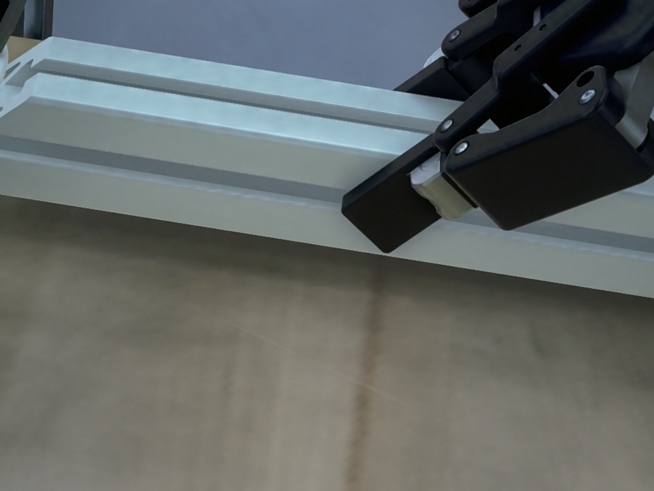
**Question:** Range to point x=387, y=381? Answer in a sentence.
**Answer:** Point x=387, y=381 appears at a camera distance of 66.7 cm.

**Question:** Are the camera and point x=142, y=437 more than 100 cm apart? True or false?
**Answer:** False

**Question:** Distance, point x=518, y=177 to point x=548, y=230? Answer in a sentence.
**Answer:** distance from point x=518, y=177 to point x=548, y=230 is roughly 7.2 cm

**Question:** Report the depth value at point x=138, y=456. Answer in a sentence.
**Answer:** The range from the camera to point x=138, y=456 is 63.0 cm.

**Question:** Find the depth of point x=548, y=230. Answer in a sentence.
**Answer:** By my estimate, point x=548, y=230 is 69.1 cm from the camera.

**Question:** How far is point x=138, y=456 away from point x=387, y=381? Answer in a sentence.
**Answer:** A string stretched from point x=138, y=456 to point x=387, y=381 would measure 8.1 cm.

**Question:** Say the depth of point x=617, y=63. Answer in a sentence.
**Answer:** The distance between the lens and point x=617, y=63 is 61.8 cm.

